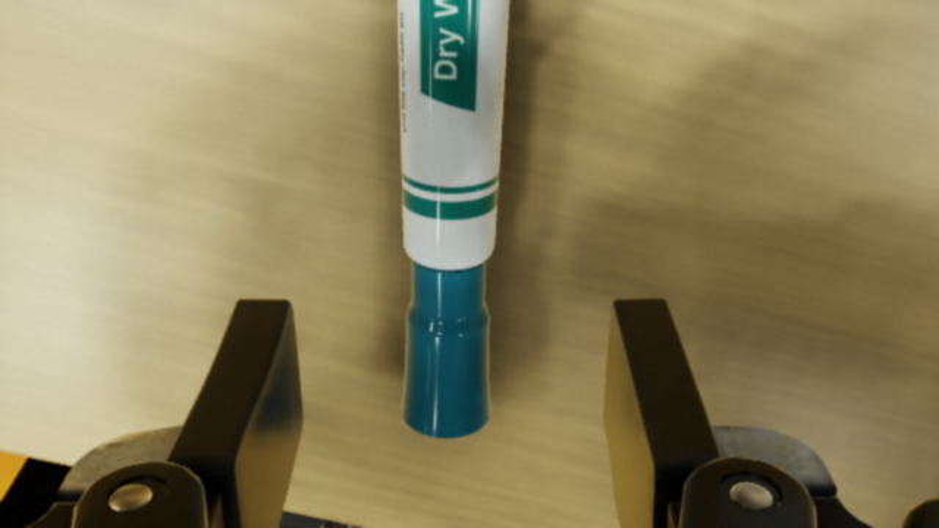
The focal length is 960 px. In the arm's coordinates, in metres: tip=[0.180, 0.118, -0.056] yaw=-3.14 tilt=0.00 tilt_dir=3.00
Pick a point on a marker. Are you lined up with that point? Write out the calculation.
Marker: at (435, 38)
Spot straight below the gripper: (454, 250)
Gap right in the image ≈ -0.003 m
Gap up in the image ≈ 0.037 m
Image right, in the arm's axes = (cos(yaw), sin(yaw)) = (cos(-3.14), sin(-3.14)) = (-1.000, -0.002)
Image up, in the arm's axes = (-sin(yaw), cos(yaw)) = (0.002, -1.000)
Move = gap right × image right + gap up × image up = -0.003 × (-1.000, -0.002) + 0.037 × (0.002, -1.000) = (0.003, -0.037) m
Target = tip + move = (0.180, 0.118) + (0.003, -0.037) = (0.183, 0.081) m
Distance to move = √(0.003² + (-0.037)²) = 0.037 m
Lined up (within 0.02 m)? 0.037 ≥ 0.02, so no
